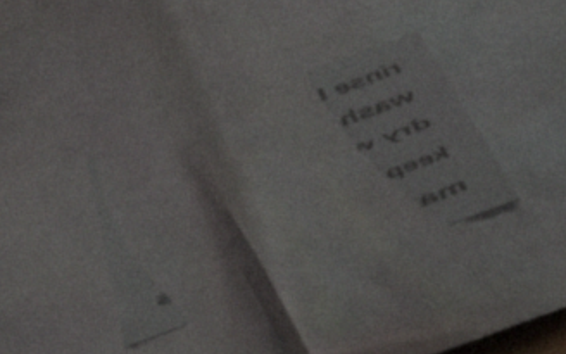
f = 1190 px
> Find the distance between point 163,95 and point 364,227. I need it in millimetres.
50
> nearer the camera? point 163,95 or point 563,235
point 563,235
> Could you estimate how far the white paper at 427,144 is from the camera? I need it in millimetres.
188
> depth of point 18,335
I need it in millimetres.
178
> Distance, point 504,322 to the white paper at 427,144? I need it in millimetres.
38
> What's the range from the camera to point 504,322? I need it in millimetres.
160
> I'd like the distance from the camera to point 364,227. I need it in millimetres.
175
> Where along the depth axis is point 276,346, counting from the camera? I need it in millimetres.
164
